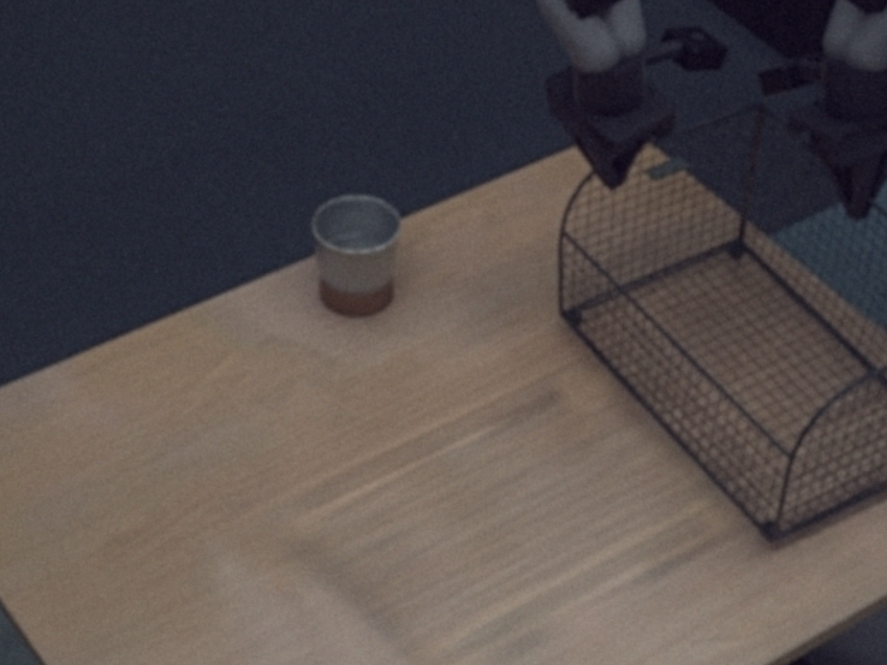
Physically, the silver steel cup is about 0.1 m in length.
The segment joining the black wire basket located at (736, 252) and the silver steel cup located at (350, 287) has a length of 0.4 m.
